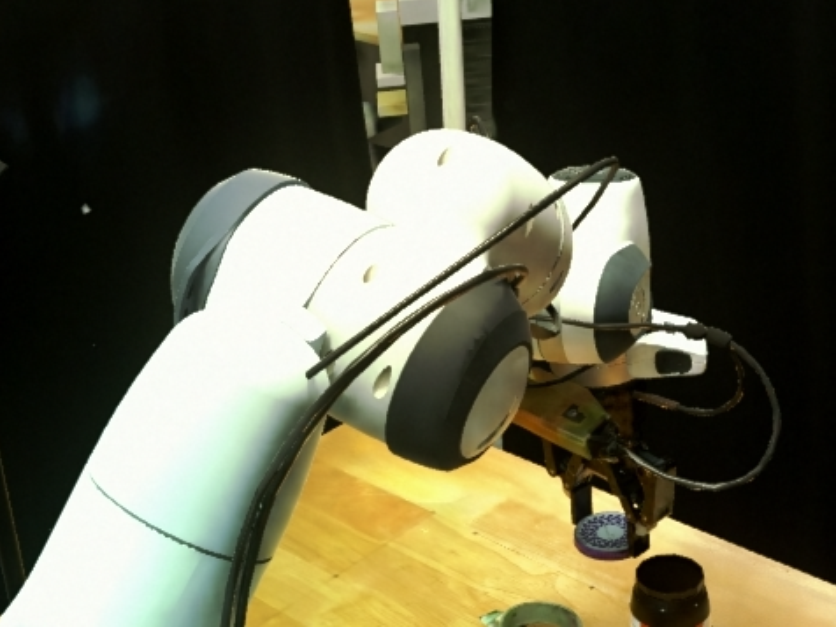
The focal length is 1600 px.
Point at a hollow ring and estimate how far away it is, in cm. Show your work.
Pixel: (552, 612)
Edge pixels: (486, 613), (575, 613)
Size in the image = 575 - 486 = 89 px
Actual size ≈ 8.7 cm
Depth = focal length * actual size / size in the image = 1600 * 8.7 / 89 = 156.4 cm
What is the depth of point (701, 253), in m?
1.904
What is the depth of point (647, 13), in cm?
180.8
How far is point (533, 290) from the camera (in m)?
0.999
